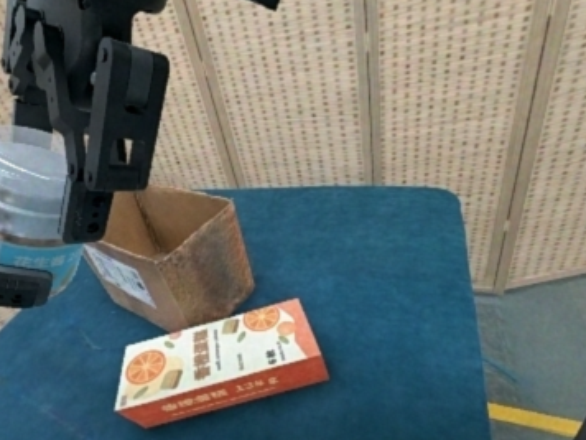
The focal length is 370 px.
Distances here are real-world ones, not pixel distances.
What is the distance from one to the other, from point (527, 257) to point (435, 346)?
3.452 feet

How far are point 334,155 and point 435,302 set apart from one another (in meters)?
0.772

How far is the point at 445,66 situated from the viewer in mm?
996

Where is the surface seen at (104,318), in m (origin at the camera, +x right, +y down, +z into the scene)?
(-0.300, 0.159, 0.532)

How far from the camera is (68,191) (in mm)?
163

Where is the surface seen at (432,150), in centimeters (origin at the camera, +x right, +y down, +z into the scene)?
(38.0, -18.5, 112.1)

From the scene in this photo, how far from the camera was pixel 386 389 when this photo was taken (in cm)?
38.6

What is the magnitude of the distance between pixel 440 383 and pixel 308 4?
921mm

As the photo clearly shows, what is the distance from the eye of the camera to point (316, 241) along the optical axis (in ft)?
2.010

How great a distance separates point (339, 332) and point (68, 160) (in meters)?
0.375

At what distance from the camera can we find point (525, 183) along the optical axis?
1.124 m

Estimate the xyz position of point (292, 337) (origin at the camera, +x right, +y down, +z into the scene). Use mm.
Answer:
(-6, 132, 398)

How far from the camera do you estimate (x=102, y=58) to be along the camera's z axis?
0.128m

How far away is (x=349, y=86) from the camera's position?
3.438ft

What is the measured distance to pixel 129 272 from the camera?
44.0 centimetres

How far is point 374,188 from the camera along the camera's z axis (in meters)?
0.720

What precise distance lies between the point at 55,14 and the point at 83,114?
0.047m

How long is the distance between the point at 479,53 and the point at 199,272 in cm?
89.8
